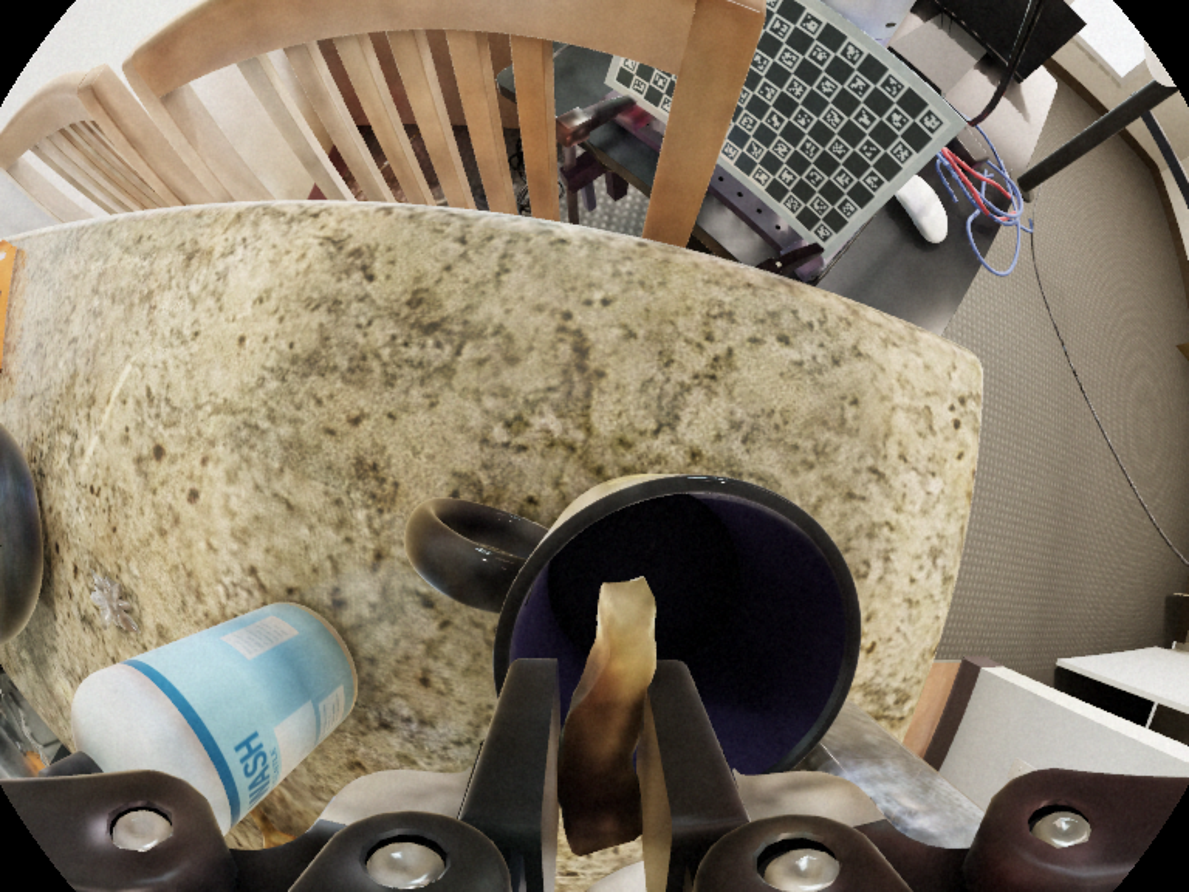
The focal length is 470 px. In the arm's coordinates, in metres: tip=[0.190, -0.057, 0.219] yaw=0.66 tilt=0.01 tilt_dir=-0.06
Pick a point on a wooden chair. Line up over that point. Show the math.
Wooden chair: pixel (694, 47)
Where the gripper would land: (594, 566)
Offset right in the image ≈ 0.046 m
Offset up in the image ≈ 0.232 m
Image right, in the arm's axes = (cos(yaw), sin(yaw)) = (cos(0.66), sin(0.66)) = (0.790, 0.613)
Image up, in the arm's axes = (-sin(yaw), cos(yaw)) = (-0.613, 0.790)
Move = offset right × image right + offset up × image up = 0.046 × (0.790, 0.613) + 0.232 × (-0.613, 0.790) = (-0.106, 0.211) m
Target = tip + move = (0.190, -0.057) + (-0.106, 0.211) = (0.084, 0.154) m
Length of the move = √((-0.106)² + 0.211²) = 0.236 m
Lined up before the move (within 0.02 m)? 0.236 ≥ 0.02, so no
